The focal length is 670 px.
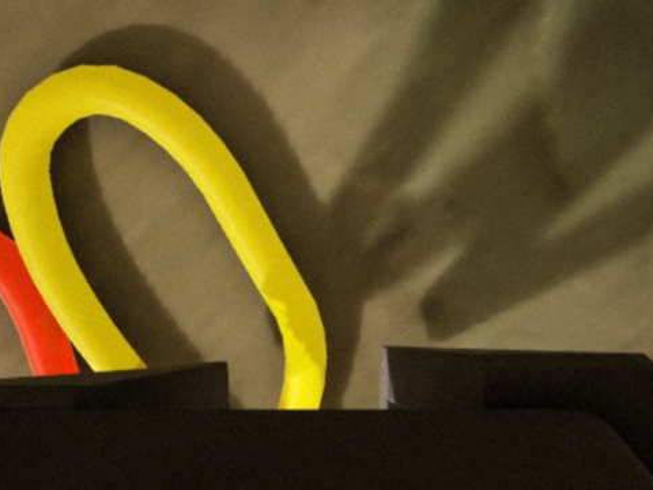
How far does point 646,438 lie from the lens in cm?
6.5

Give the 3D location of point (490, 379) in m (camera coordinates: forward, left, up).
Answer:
(0.063, -0.015, -0.013)

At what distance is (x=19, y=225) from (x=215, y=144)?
41 millimetres

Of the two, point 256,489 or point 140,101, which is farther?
point 140,101

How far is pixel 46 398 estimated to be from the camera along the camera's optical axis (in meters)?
0.064

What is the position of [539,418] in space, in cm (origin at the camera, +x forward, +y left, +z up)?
(6.1, -1.9, -1.6)

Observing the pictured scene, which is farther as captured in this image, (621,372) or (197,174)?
(197,174)

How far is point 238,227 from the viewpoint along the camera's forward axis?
0.419ft

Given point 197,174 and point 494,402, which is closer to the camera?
point 494,402

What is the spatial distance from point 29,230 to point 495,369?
99mm

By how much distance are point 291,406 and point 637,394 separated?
91 mm

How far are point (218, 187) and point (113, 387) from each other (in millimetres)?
58

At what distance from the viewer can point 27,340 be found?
0.452 ft

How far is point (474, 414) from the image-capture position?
0.201ft

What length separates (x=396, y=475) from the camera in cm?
5.4

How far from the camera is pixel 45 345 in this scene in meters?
0.138

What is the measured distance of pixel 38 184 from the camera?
126 millimetres
